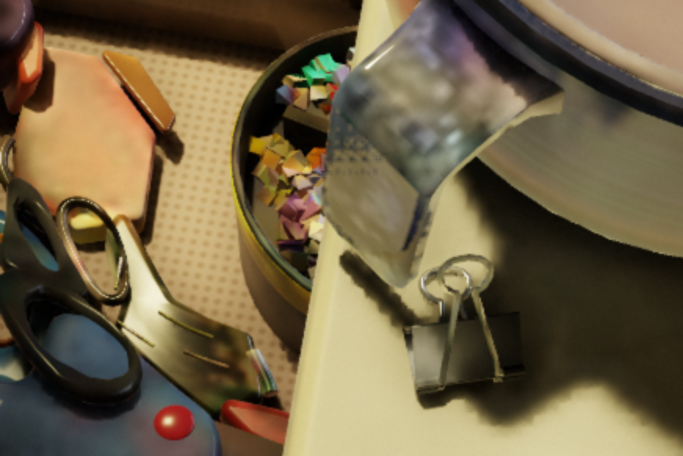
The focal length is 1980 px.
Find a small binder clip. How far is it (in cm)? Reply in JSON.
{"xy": [436, 342], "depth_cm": 26.5}
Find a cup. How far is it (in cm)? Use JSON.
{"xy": [448, 28], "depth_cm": 24.9}
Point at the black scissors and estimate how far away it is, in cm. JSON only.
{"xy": [19, 278], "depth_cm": 45.8}
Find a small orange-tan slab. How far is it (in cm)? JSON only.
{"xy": [159, 108], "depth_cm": 50.5}
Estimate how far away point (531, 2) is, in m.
0.233
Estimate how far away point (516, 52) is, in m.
0.244
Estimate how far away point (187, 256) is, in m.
0.498
